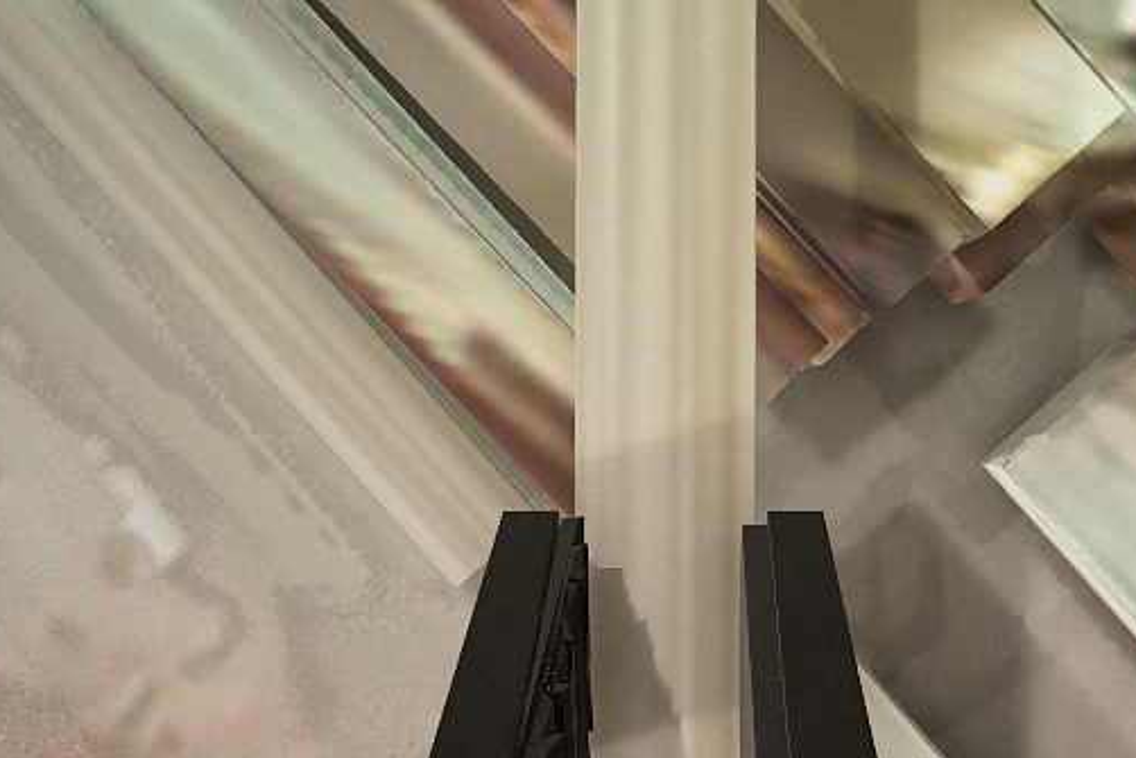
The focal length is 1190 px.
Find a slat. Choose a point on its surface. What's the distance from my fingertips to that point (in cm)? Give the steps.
Where the fingertips would meet: pixel (664, 613), depth ≈ 14.4 cm
Slat: pixel (508, 369), depth ≈ 18.5 cm
Ahead = object depth - fingertip depth = 18.5 - 14.4 = 4.1 cm
Right of the fingertips ≈ -2.5 cm
Down from the fingertips ≈ -3.1 cm
Straight-line distance = √(ahead² + right² + down²) = √(4.1² + (-2.5)² + (-3.1)²) = 5.7 cm
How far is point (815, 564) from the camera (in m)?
0.129
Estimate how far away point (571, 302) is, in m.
0.225
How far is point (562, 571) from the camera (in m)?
0.127
